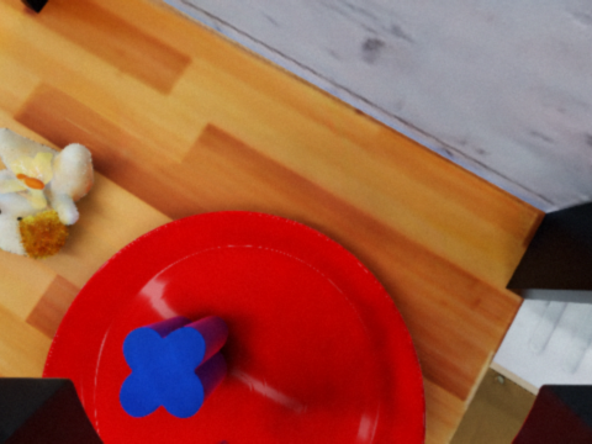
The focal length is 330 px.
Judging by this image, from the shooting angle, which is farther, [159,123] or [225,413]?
[159,123]

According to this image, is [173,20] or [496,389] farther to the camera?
[496,389]

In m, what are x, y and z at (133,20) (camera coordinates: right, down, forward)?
(-0.102, -0.127, 0.205)

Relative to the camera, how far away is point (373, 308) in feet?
0.56

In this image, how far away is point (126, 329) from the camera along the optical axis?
178 millimetres

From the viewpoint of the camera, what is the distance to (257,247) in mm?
182

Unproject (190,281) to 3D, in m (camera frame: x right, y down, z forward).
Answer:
(-0.058, 0.033, 0.180)

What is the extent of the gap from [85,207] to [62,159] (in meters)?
0.04

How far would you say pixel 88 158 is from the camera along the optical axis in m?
0.17

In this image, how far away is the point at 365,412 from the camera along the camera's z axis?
169mm

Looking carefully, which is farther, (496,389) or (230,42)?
(496,389)

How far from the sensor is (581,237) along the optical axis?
148 millimetres

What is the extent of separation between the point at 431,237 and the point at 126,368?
0.18m

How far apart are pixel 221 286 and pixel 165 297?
0.103 feet

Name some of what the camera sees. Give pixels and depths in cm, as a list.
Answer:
- blue block (181,385): 13.4 cm

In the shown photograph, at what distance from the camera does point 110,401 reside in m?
0.17

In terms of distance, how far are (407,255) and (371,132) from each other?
73 mm

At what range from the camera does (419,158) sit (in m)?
0.19
